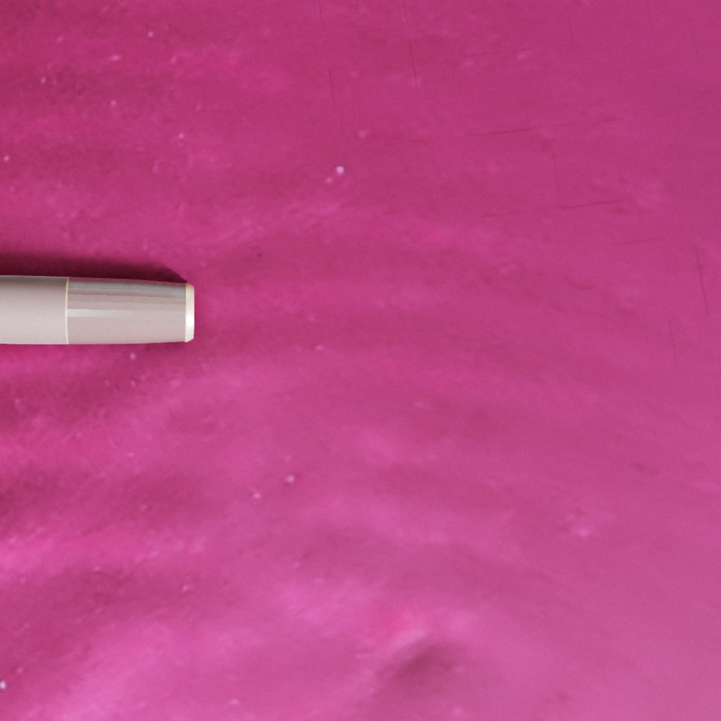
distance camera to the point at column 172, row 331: 32 cm.
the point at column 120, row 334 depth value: 31 cm.
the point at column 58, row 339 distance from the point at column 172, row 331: 3 cm.
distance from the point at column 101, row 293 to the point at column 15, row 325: 2 cm.
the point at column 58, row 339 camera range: 31 cm.
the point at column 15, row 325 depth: 31 cm.
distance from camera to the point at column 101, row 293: 31 cm.
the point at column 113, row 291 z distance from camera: 31 cm.
